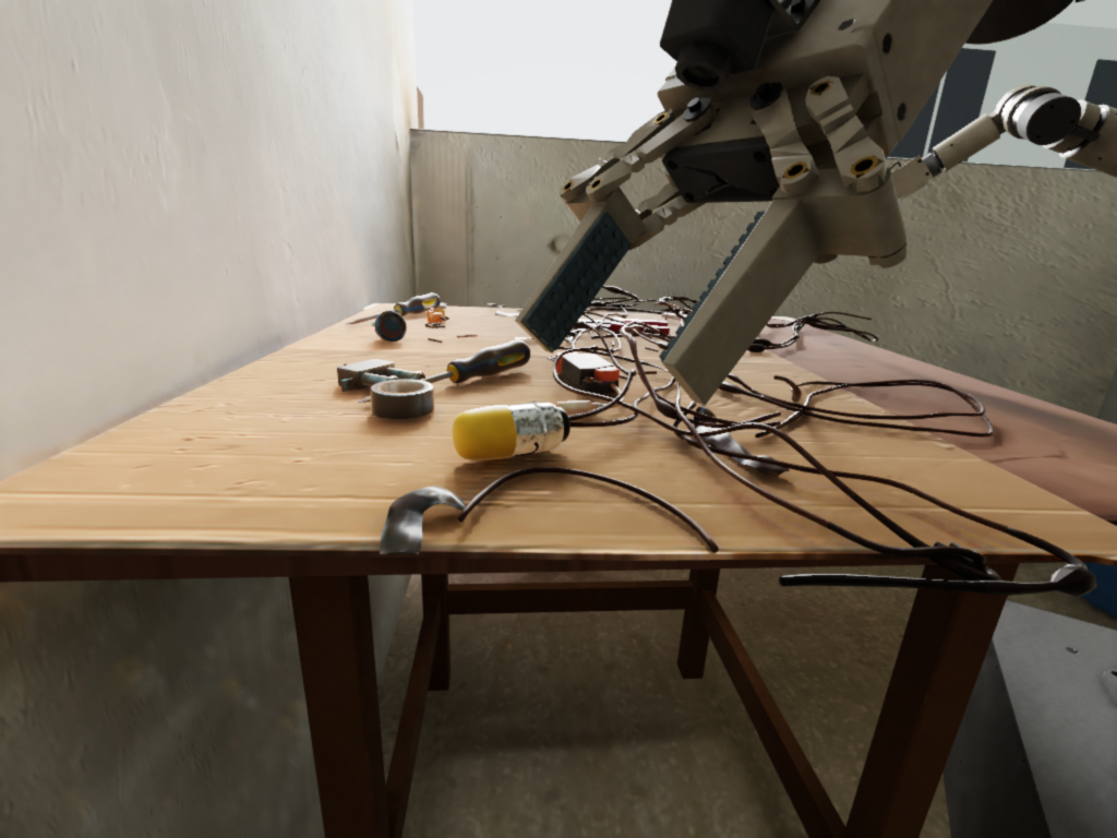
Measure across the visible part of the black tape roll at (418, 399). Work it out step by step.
Actual size ≈ 4.1 cm
Edges: (370, 399), (433, 399)
Apparent size = 433 - 370 = 63 px
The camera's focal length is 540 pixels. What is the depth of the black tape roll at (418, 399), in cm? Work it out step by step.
Depth = focal length · actual size / apparent size = 540 · 4.1 / 63 = 35.1 cm
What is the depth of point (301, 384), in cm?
43.1
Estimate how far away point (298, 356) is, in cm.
52.2
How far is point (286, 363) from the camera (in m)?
0.49
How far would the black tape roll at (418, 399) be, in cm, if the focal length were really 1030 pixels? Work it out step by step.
Depth = focal length · actual size / apparent size = 1030 · 4.1 / 63 = 67.0 cm
